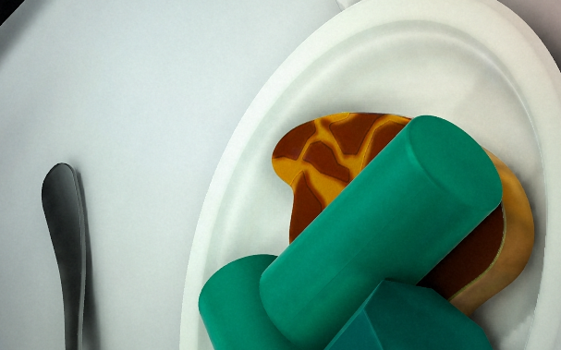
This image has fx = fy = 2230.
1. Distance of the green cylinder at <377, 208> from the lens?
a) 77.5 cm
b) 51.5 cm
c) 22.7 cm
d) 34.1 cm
b
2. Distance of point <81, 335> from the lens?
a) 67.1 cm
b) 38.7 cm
a
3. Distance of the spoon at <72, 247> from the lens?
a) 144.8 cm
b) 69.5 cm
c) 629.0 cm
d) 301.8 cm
b
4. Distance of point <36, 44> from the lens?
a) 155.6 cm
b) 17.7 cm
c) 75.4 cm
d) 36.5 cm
c
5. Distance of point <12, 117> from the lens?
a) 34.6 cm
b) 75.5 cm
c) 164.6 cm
b
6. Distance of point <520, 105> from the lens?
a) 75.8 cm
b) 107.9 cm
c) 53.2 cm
c
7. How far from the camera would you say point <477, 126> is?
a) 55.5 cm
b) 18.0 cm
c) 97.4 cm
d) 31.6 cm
a
